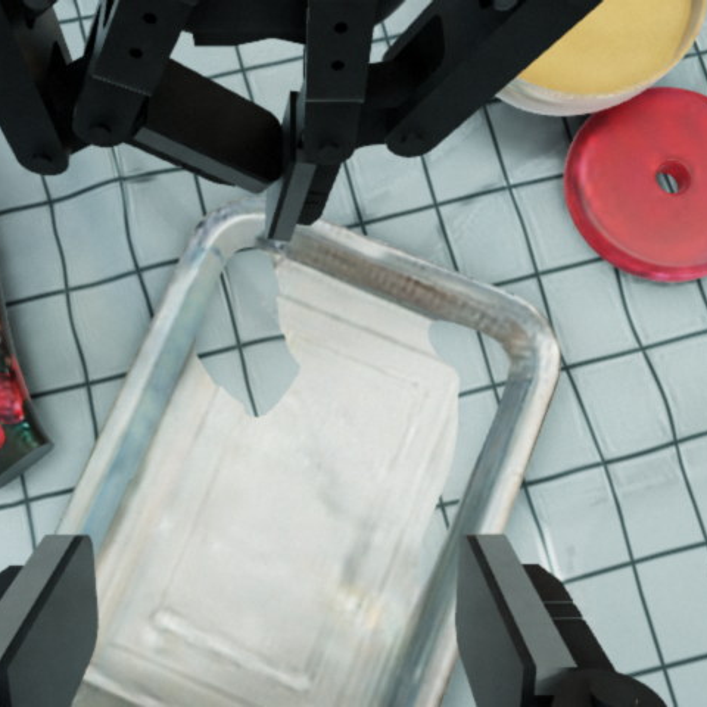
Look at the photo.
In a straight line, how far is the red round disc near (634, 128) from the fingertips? 326 millimetres
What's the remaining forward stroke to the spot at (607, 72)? 244 millimetres
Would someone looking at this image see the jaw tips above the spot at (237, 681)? Yes
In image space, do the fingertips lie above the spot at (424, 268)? No
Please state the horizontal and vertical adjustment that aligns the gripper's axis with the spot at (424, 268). Right 61 millimetres, up 18 millimetres
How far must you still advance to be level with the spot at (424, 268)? 237 millimetres
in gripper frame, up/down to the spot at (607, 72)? Up 104 millimetres
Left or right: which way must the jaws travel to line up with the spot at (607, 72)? Right
